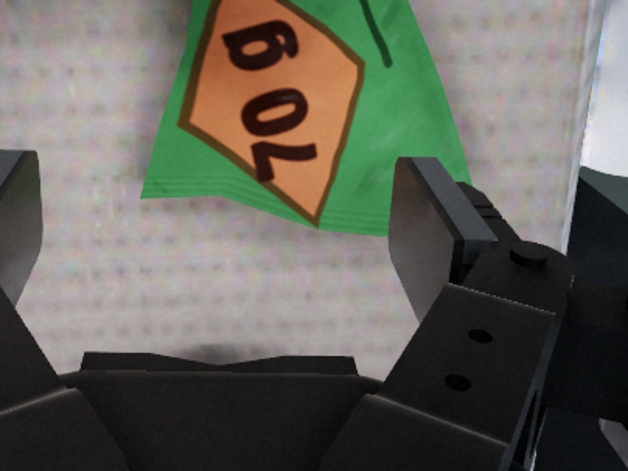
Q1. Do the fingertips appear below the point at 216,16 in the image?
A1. Yes.

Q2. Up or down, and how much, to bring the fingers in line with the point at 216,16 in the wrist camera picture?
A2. To bring the jaws onto the point at 216,16 vertically in the wrist view, the gripper should travel 2.2 centimetres up.

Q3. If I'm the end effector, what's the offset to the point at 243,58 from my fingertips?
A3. Along the gripper's own axes, the point at 243,58 is offset from the fingertips by 0.7 centimetres right, 1.2 centimetres up and 6.6 centimetres forward.

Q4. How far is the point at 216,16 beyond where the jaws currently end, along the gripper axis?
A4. The approach depth from the fingertips to the point at 216,16 is about 7.2 centimetres.

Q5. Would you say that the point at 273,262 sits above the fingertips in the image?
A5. No.

